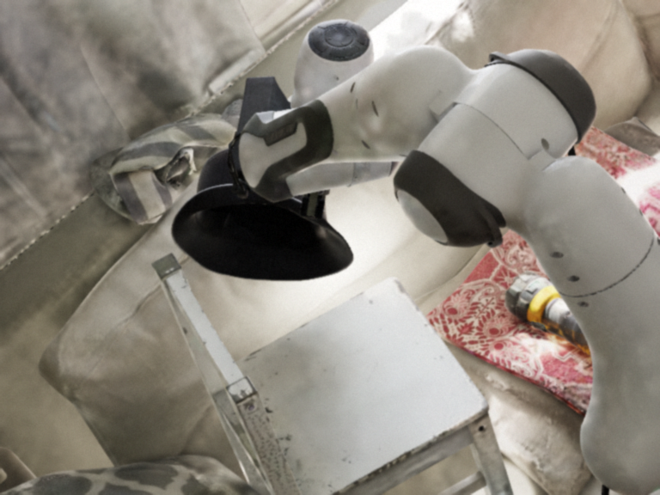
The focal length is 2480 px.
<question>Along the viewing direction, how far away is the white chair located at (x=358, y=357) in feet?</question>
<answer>The distance from the camera to the white chair located at (x=358, y=357) is 10.5 ft.</answer>
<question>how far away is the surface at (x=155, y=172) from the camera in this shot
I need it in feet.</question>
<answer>The distance between the camera and the surface at (x=155, y=172) comes out to 10.9 ft.</answer>
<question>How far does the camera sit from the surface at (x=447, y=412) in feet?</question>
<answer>The distance between the lens and the surface at (x=447, y=412) is 10.2 ft.</answer>
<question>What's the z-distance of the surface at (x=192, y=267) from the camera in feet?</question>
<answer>The surface at (x=192, y=267) is at a depth of 10.8 ft.</answer>
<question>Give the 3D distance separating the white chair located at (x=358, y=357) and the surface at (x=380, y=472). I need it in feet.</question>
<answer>As the crow flies, the white chair located at (x=358, y=357) to the surface at (x=380, y=472) is 0.6 ft.</answer>
